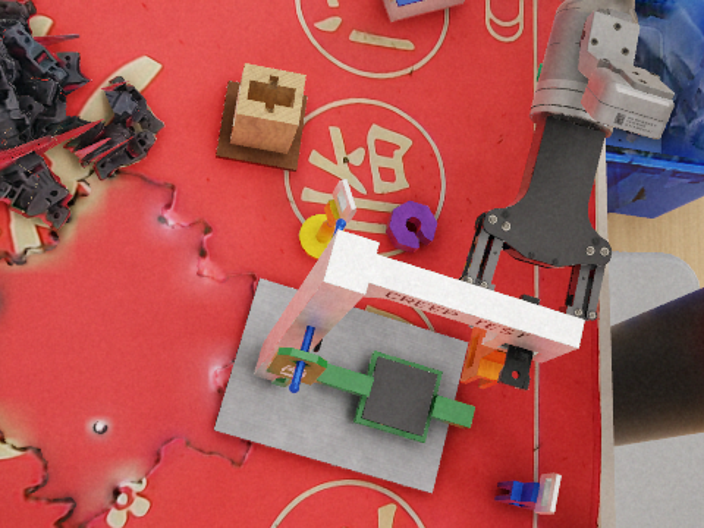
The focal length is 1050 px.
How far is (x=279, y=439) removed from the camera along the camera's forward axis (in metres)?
0.84

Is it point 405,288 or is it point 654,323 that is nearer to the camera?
point 405,288

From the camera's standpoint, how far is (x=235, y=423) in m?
0.84

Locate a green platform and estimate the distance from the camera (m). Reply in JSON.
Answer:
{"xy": [411, 389], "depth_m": 0.850}

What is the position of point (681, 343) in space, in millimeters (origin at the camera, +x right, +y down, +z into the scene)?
(286, 70, 912)

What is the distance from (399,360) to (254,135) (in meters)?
0.22

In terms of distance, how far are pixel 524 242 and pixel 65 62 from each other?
42.9 cm

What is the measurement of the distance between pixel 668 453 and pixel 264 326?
84.0 cm

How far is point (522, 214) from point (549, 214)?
18mm

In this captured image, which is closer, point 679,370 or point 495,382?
point 495,382

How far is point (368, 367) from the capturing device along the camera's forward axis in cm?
85.3

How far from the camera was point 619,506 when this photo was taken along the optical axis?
1.45 meters

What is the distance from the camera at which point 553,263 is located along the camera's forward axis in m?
0.69

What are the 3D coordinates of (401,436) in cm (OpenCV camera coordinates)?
(4.0, 13.9, 84.7)

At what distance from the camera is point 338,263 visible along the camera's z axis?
1.707 feet

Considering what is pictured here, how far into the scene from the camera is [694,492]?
58.25 inches

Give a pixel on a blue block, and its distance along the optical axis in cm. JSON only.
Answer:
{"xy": [546, 497], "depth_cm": 80.4}

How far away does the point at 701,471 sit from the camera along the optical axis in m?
1.49

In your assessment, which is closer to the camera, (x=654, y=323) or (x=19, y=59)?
(x=19, y=59)
